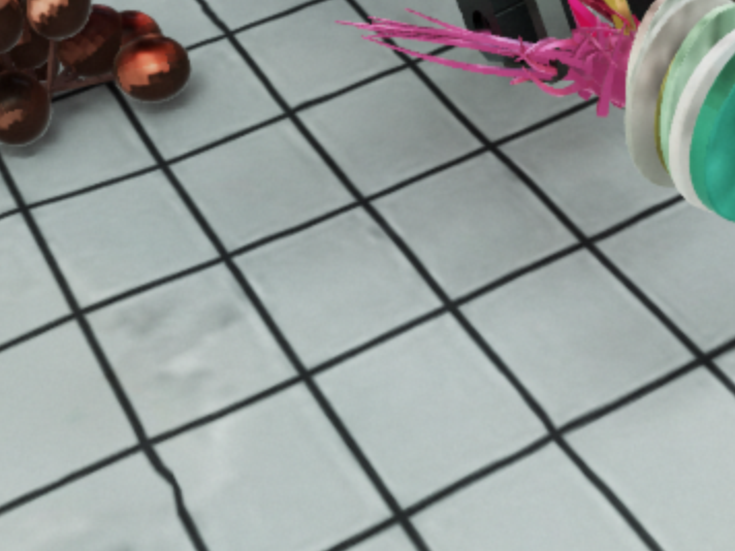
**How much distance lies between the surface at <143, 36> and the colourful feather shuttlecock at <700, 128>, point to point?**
0.206 metres

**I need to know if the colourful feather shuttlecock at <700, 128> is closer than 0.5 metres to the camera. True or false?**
True

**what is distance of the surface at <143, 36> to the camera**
0.394 metres

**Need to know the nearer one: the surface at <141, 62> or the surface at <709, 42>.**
The surface at <709, 42>

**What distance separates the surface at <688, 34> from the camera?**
0.236 metres

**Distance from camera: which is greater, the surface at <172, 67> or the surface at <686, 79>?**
The surface at <172, 67>

